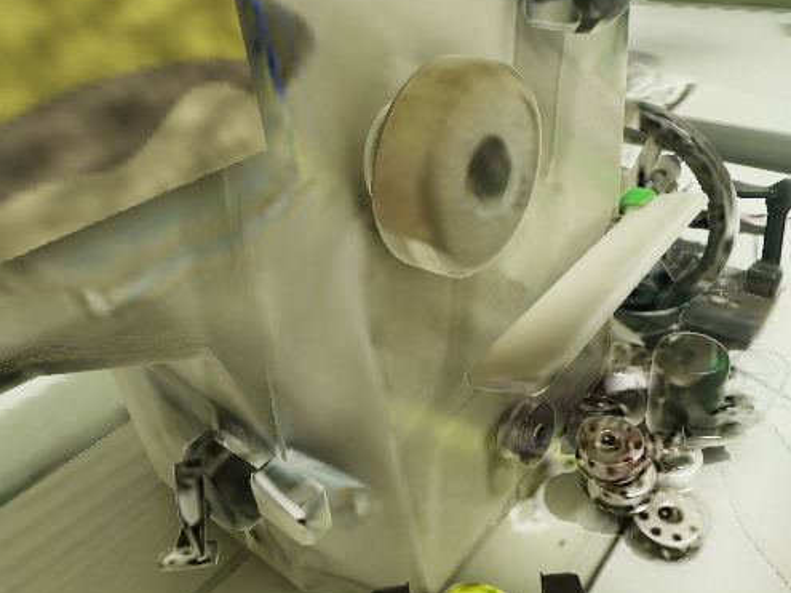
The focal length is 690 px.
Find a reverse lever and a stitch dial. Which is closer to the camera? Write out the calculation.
Reverse lever: at (547, 349), depth ≈ 16.2 cm
Stitch dial: at (478, 155), depth ≈ 12.7 cm
Comparison: 12.7 < 16.2
Closer: stitch dial
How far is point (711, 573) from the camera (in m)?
0.201
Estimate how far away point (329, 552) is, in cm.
19.1
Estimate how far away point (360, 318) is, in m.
0.149
